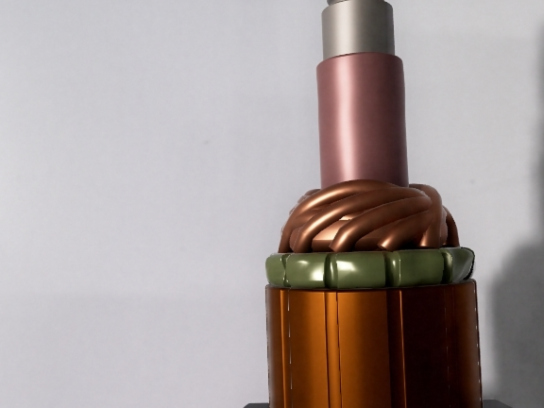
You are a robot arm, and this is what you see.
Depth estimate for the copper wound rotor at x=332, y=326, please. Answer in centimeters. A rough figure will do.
About 8 centimeters

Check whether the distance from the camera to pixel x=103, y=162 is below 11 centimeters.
Nope

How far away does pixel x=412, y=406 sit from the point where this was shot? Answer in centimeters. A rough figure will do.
About 8 centimeters

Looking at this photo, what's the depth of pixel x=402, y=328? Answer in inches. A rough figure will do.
About 3 inches

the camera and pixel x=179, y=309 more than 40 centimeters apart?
Nope

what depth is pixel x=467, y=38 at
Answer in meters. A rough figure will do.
About 0.16 meters

